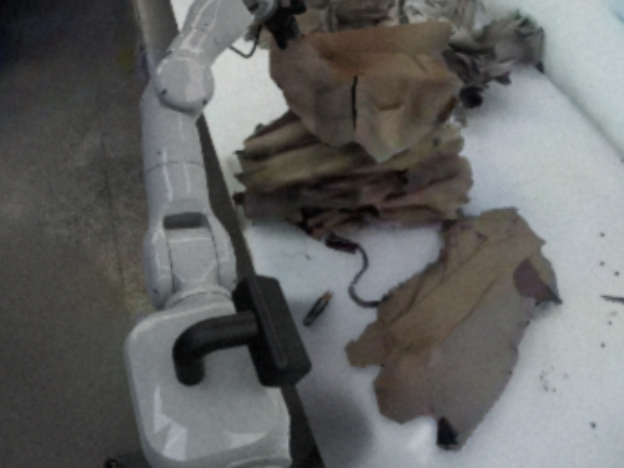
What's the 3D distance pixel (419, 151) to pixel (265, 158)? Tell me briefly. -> Straight line: 0.341 m.
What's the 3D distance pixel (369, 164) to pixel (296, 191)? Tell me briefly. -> Straight line: 0.178 m.
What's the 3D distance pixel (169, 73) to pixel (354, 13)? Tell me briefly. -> Straight line: 1.277 m.
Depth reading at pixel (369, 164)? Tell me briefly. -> The camera is 1.179 m from pixel (369, 164).
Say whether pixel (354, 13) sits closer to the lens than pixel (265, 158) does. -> No.
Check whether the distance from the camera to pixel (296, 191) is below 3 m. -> Yes.
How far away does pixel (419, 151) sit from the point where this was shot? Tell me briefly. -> Maybe 1.177 m.
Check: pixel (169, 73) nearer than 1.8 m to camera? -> Yes.
